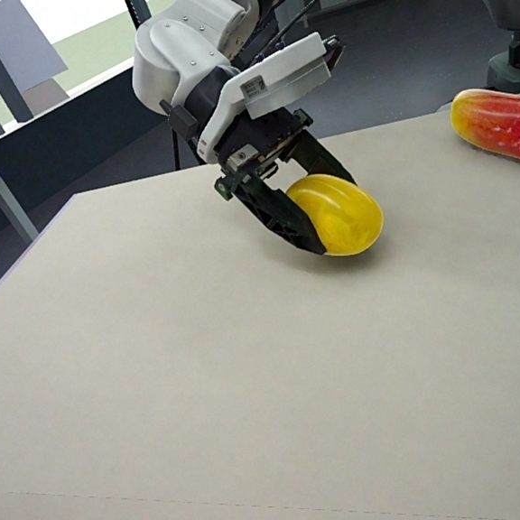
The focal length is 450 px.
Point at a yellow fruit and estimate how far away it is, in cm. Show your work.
Location: (350, 222)
Endpoints: (315, 174), (364, 249)
Span in pixels = √((364 − 315)² + (249 − 174)²) = 90 px
True span ≈ 6.1 cm
Distance = focal length × true span ÷ span in pixels = 450 × 6.1 ÷ 90 = 30.5 cm
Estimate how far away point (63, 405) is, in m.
0.298
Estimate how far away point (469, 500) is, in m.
0.182
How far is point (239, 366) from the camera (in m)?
0.276
